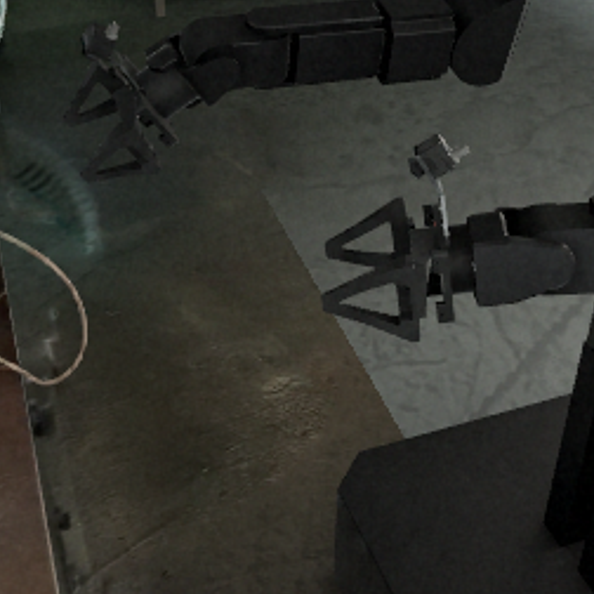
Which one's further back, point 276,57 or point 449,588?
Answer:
point 449,588
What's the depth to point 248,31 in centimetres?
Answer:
106.7
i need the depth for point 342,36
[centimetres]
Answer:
108.2
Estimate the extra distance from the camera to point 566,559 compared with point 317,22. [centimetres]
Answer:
36.5
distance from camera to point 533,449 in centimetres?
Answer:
161.0
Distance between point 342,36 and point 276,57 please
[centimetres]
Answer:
7.5
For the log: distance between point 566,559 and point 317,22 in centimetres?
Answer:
84.6
